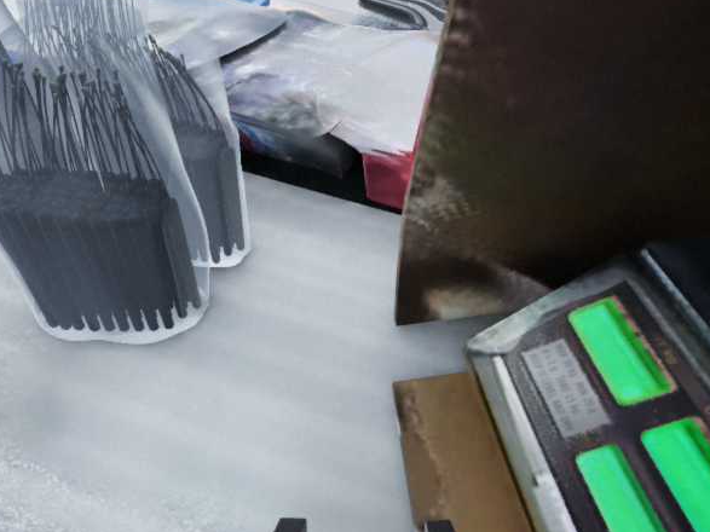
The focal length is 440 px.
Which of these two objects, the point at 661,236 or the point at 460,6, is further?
the point at 661,236

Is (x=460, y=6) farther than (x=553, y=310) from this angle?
No

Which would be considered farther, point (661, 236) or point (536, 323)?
point (661, 236)

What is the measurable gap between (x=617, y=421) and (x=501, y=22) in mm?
218

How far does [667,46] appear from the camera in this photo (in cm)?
21.9

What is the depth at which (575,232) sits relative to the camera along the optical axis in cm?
31.6

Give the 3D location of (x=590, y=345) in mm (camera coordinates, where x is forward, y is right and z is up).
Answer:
(268, 148, -50)

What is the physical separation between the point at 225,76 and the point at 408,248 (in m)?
0.29

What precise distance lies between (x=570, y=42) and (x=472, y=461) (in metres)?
0.24

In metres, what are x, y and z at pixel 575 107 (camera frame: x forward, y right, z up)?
(0.238, 0.121, 0.087)

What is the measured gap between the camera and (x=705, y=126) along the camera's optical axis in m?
0.26

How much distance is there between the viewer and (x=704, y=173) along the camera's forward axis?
0.965 ft

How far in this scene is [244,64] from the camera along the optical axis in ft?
1.57

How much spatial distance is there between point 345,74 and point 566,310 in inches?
12.15

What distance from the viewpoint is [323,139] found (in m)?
0.40

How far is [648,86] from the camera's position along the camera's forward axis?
0.23 meters

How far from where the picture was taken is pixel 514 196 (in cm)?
28.1
